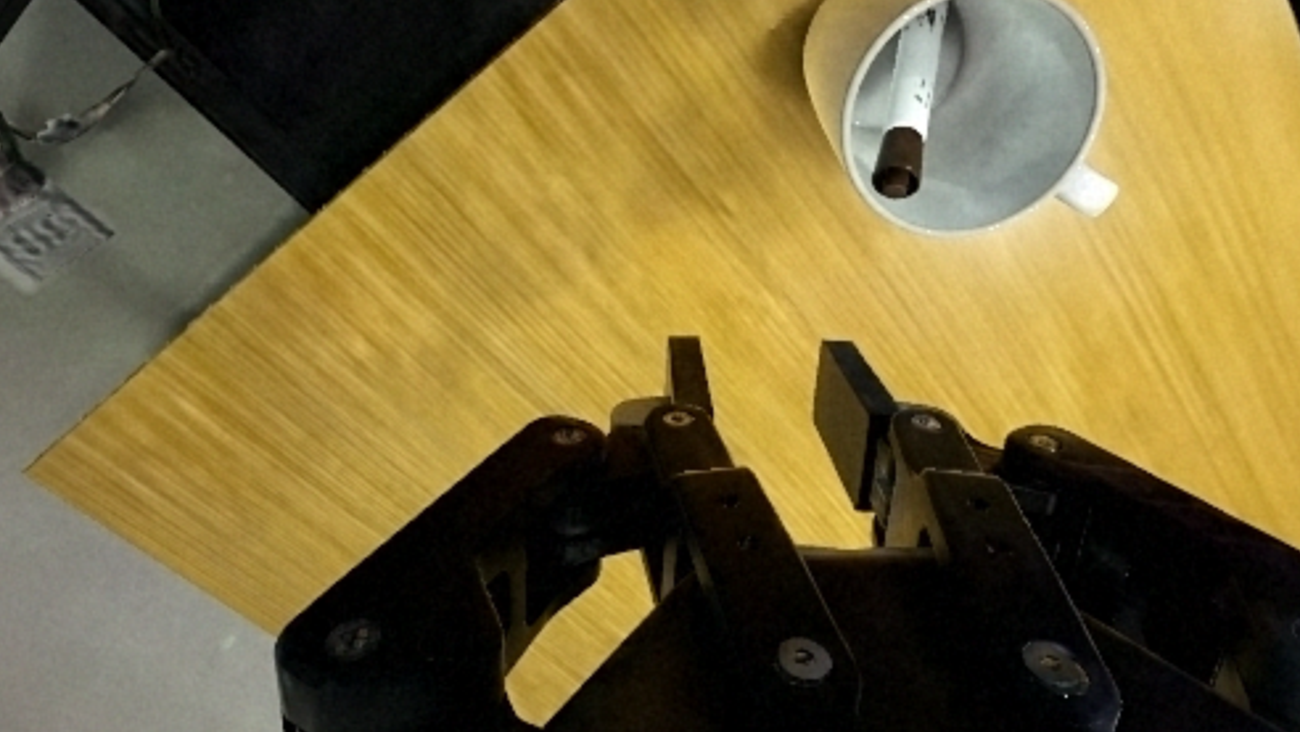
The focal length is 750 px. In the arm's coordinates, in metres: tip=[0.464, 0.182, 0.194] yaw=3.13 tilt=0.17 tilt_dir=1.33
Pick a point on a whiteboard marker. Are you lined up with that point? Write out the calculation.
Whiteboard marker: at (920, 48)
Spot straight below the gripper: (708, 110)
Gap right in the picture ≈ 0.082 m
Gap up in the picture ≈ 0.044 m
Picture right, in the arm's axes = (cos(yaw), sin(yaw)) = (cos(3.13), sin(3.13)) = (-1.000, 0.012)
Picture up, in the arm's axes = (-sin(yaw), cos(yaw)) = (-0.012, -1.000)
Move = gap right * picture right + gap up * picture up = 0.082 * (-1.000, 0.012) + 0.044 * (-0.012, -1.000) = (-0.083, -0.043) m
Goal = tip + move = (0.464, 0.182) + (-0.083, -0.043) = (0.381, 0.139) m
Length of the move = sqrt((-0.083)^2 + (-0.043)^2) = 0.093 m
Lined up (within 0.02 m)? 0.093 >= 0.02, so no
